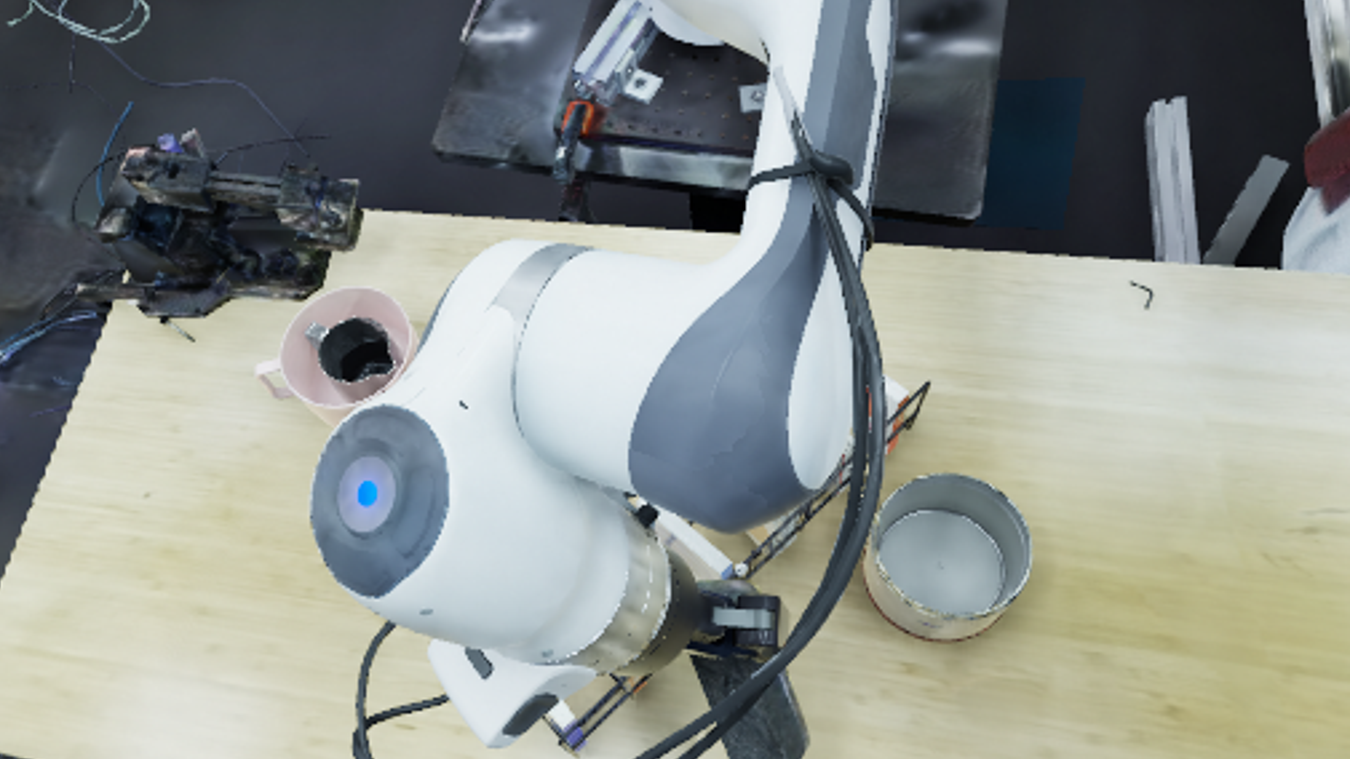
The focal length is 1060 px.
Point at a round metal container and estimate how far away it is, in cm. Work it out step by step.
Pixel: (947, 533)
Opposite edges: (890, 624), (998, 489)
Size in pixels = √((998 - 890)² + (624 - 489)²) = 173 px
Physical size ≈ 13.6 cm
Distance from the camera = focal length · physical size / size in pixels = 1060 · 13.6 / 173 = 83.3 cm
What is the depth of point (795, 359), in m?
0.368
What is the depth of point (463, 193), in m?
2.073
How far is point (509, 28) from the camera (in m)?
1.267
